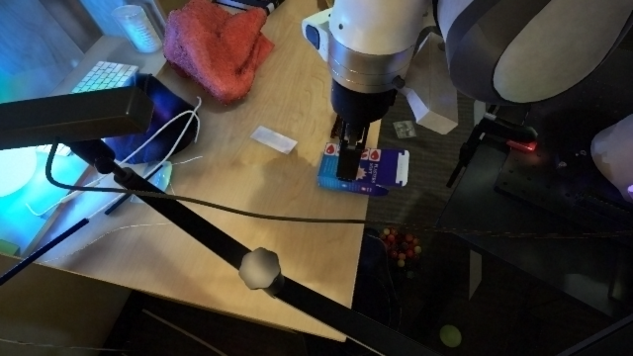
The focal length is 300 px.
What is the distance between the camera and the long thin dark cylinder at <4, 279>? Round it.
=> 46 centimetres
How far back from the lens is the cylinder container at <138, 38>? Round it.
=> 74 centimetres
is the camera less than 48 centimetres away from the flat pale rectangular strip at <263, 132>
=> nope
